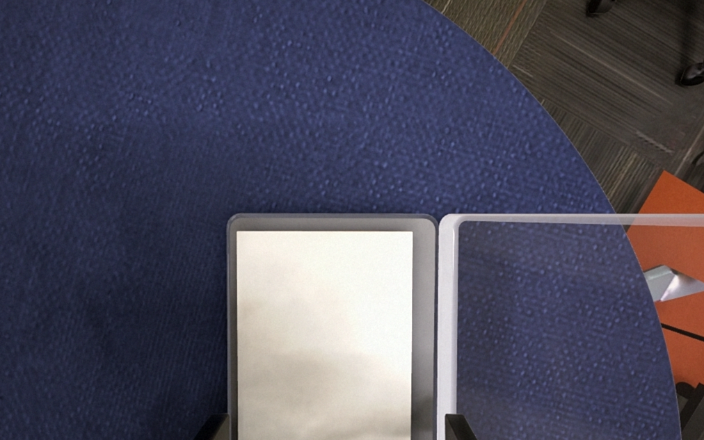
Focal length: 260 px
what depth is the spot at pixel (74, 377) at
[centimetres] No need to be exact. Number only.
14
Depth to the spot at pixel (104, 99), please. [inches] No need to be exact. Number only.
5
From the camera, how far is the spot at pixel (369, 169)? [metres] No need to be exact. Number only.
0.13
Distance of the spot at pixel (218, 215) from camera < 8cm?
No
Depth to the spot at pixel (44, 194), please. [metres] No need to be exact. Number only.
0.13
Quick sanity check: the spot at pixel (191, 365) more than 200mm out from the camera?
No
